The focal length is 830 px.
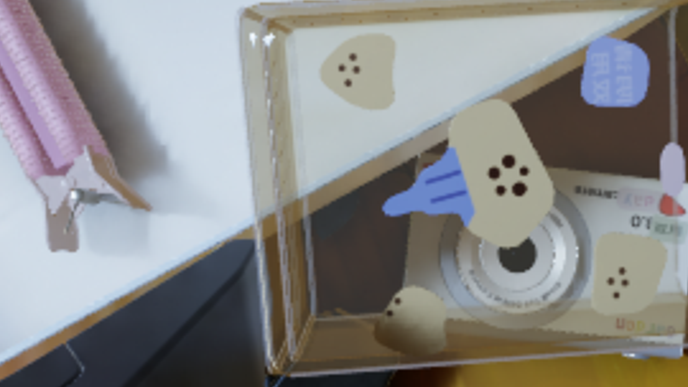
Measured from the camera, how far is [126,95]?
0.290 meters

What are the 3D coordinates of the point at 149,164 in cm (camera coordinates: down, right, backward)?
(-1.0, -6.6, -28.7)

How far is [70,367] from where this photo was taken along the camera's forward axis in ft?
0.235

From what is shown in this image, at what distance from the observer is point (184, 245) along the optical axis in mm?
284

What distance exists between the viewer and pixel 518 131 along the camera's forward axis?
98 millimetres

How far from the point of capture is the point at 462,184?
99 millimetres

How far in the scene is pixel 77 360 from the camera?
0.074 m

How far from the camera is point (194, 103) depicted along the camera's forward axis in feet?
0.945

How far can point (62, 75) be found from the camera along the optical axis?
27.5 centimetres
